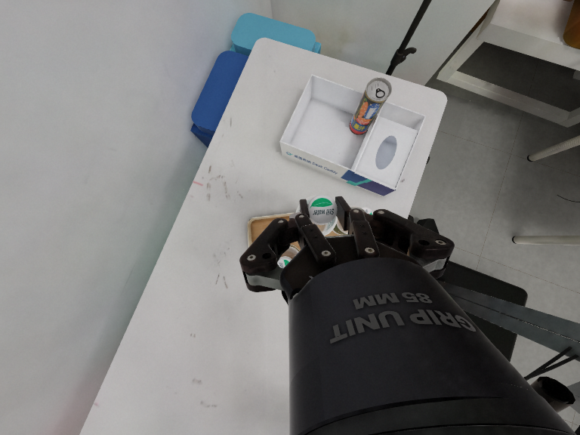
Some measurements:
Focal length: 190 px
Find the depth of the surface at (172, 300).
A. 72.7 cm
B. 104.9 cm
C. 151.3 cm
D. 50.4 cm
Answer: D.
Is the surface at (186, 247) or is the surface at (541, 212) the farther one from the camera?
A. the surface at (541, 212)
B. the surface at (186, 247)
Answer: A.
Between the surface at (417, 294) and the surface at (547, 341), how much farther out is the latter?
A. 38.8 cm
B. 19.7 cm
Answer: A.
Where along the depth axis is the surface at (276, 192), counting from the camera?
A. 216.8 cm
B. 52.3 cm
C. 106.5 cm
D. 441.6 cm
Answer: B.
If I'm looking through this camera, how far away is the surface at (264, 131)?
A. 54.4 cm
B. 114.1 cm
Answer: A.
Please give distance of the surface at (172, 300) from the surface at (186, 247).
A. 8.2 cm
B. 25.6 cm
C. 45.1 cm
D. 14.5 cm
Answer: D.
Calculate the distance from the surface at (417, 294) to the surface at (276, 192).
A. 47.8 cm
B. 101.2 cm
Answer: A.
